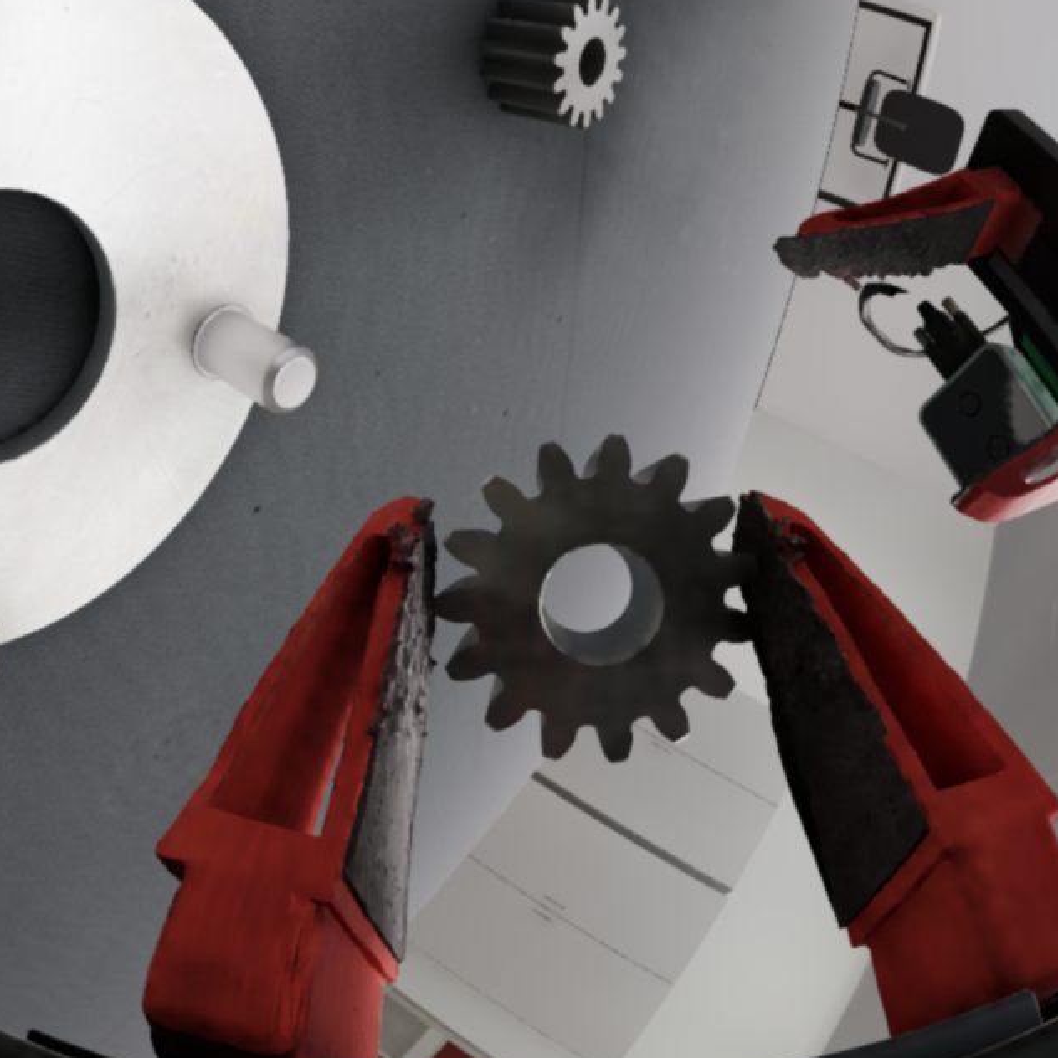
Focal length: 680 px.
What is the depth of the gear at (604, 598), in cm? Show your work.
Real size ≈ 3.7 cm
Endpoints: (432, 598), (724, 598)
Apparent size = 724 − 432 = 292 px
Depth = focal length × real size / apparent size = 680 × 3.7 / 292 = 8.6 cm
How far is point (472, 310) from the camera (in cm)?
23.1
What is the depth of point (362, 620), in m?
0.085
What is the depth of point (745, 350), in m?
0.681
